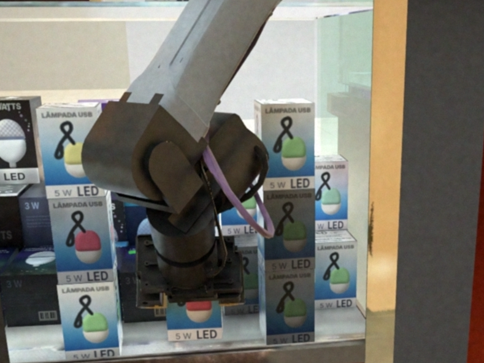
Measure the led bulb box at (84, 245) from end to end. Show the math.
Physical size ~ 9.5 cm
Edge pixels: (79, 197), (89, 282)
Size in the image = sqrt((89 - 79)**2 + (282 - 197)**2) = 86 px
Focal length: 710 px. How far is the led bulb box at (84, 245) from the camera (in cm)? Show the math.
Distance from the camera = focal length * physical size / size in the image = 710 * 9.5 / 86 = 78.4 cm
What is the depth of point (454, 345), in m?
0.406
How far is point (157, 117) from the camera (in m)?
0.539
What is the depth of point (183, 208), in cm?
59.5
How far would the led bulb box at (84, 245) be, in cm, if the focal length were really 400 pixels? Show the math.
Distance from the camera = focal length * physical size / size in the image = 400 * 9.5 / 86 = 44.2 cm
